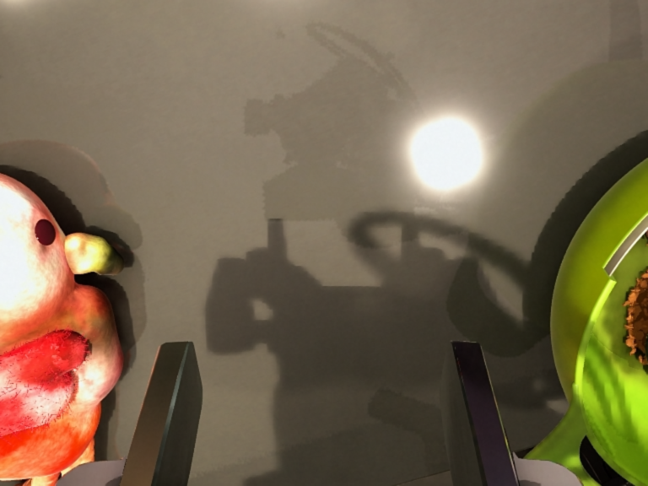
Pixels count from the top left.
Taking depth into account, the surface at <587, 270> and the surface at <24, 240> are 9.4 inches apart.
The z-distance from the camera to the surface at <589, 343> is 12.1 inches.
The camera sees the surface at <587, 270> at a depth of 9.0 inches.
In the real scene, the surface at <589, 343> and the surface at <452, 380> are separated by 8.7 inches, point to point.
Of the surface at <645, 297> and the surface at <24, 240>, the one with the larger depth is the surface at <645, 297>.
From where the picture was taken, the surface at <599, 348> is about 12.2 inches away.
In the comparison between the surface at <452, 380> and the surface at <608, 346>, the closer to the camera is the surface at <452, 380>.
The surface at <645, 297> and the surface at <599, 348> sit about 1.5 inches from each other.
